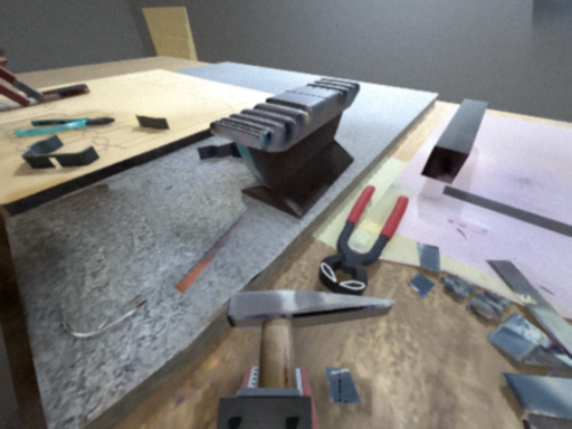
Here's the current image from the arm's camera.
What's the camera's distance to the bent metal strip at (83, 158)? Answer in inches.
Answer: About 13.9 inches
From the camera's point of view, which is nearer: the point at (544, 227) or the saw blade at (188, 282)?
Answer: The saw blade at (188, 282)
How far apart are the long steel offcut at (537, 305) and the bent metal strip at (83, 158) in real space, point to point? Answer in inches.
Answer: About 25.0 inches
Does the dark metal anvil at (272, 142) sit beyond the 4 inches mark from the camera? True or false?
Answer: True
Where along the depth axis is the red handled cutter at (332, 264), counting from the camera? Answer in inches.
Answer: About 9.8 inches
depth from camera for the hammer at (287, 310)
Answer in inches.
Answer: About 6.5 inches
